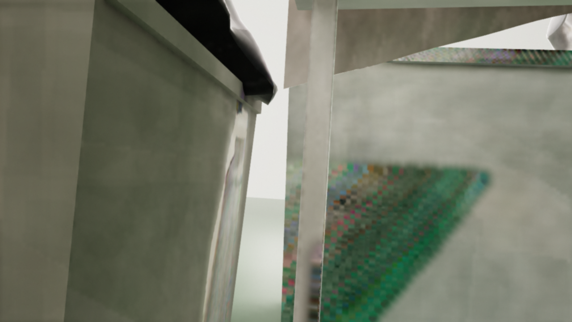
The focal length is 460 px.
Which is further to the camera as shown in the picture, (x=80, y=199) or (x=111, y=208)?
(x=111, y=208)

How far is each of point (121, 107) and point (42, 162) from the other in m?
0.084

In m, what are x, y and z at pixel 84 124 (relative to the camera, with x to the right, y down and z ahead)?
(-0.158, -0.028, 0.363)

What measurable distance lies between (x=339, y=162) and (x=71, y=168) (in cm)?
60.3

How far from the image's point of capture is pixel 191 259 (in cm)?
66.2

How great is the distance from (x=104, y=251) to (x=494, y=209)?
71.2 centimetres

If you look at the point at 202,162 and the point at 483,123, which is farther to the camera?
the point at 483,123

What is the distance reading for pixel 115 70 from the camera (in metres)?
0.401

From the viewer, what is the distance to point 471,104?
87.0 centimetres

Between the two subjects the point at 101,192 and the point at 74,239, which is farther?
the point at 101,192

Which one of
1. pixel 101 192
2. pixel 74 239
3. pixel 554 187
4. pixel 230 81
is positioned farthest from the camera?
pixel 554 187

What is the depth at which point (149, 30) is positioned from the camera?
44.9cm

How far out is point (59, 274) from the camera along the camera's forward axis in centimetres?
36.4

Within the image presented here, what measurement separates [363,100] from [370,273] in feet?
1.091

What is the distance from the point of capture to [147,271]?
1.683 ft

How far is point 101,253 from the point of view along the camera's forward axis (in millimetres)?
410

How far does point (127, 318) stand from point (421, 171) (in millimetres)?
602

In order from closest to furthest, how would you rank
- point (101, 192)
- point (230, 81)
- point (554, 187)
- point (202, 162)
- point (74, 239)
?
point (74, 239), point (101, 192), point (202, 162), point (230, 81), point (554, 187)

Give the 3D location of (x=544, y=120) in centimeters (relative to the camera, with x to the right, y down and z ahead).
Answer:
(47.6, -7.5, 85.3)

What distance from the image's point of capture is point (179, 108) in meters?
0.559

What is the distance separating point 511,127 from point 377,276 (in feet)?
1.230

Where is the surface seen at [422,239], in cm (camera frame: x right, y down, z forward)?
(26.0, 15.0, 88.0)

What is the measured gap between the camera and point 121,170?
1.415ft
